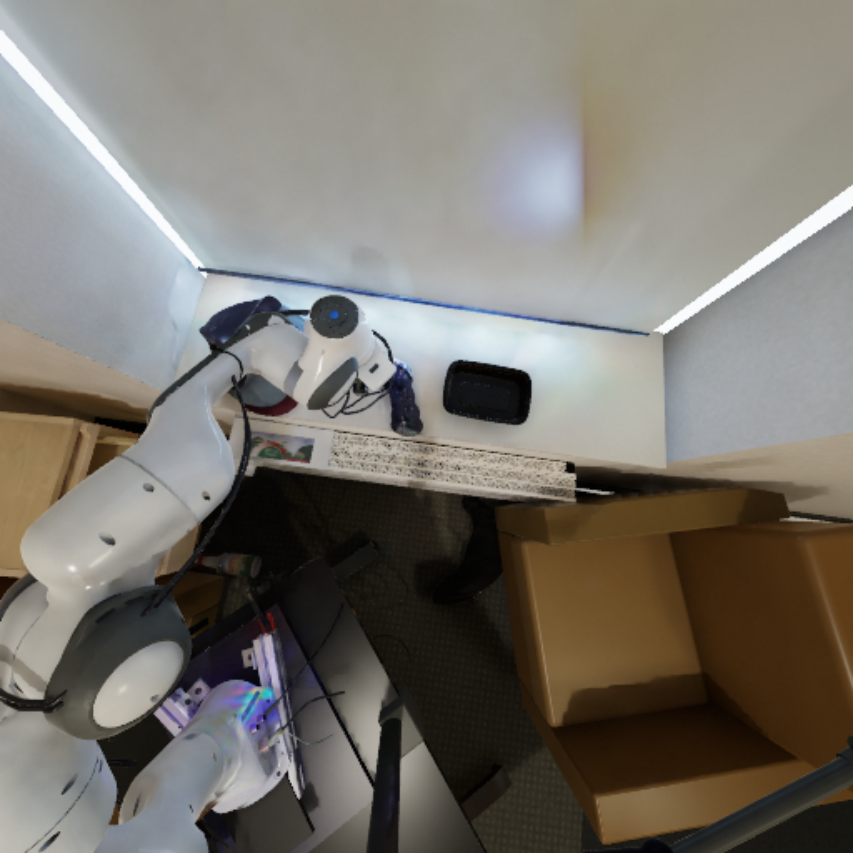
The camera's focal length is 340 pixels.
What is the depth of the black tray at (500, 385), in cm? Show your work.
Real span ≈ 22.8 cm
Edge pixels: (443, 385), (531, 399)
Span in pixels = √((531 − 443)² + (399 − 385)²) = 89 px
Distance = focal length × real span / span in pixels = 340 × 22.8 / 89 = 87.1 cm
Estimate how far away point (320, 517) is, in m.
1.58
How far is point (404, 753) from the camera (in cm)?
73.9
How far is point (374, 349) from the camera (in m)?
0.62
